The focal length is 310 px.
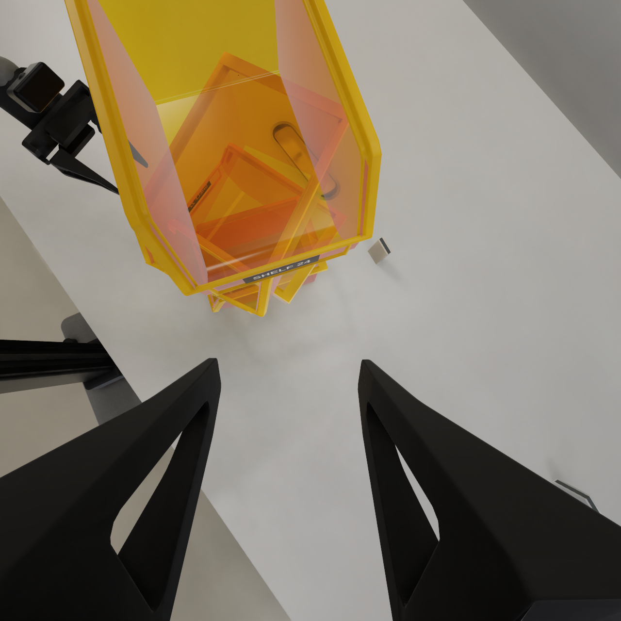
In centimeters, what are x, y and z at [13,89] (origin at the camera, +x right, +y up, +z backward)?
(-27.6, 20.6, -28.9)

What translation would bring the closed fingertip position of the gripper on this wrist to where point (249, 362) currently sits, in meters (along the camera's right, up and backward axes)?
(-0.122, -0.088, -0.543)

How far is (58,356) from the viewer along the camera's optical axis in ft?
2.792

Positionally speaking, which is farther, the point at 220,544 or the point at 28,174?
the point at 220,544

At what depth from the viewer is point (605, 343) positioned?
2.296 feet

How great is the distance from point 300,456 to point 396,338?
0.319m

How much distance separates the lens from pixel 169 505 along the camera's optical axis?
83 millimetres

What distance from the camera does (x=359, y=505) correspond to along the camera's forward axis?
629mm

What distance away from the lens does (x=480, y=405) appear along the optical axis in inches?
26.29

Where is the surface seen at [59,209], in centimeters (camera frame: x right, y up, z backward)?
(-54.6, 22.0, -67.8)

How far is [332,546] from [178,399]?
705mm

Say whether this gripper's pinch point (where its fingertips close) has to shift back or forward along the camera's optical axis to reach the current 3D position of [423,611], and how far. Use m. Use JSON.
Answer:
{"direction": "back", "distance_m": 0.052}

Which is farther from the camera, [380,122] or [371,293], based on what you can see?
[380,122]

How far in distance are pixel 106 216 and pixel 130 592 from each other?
2.595 feet

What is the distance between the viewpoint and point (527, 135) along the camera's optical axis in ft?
2.490

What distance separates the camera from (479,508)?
4.4 centimetres

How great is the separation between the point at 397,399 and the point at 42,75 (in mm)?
428

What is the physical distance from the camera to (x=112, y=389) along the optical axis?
45.99 inches

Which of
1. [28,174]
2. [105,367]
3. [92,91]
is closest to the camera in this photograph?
[92,91]

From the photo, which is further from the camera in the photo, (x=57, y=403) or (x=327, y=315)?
(x=57, y=403)

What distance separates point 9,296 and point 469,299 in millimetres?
1829

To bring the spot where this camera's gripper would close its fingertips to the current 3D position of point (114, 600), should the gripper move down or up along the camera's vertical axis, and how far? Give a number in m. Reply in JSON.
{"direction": "down", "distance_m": 0.028}

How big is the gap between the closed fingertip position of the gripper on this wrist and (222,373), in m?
0.576

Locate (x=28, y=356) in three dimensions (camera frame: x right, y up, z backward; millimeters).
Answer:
(-685, -111, -757)

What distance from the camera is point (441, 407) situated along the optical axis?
66.3cm

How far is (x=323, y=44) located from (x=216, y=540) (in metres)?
1.626

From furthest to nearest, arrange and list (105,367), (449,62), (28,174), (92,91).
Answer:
1. (105,367)
2. (449,62)
3. (28,174)
4. (92,91)
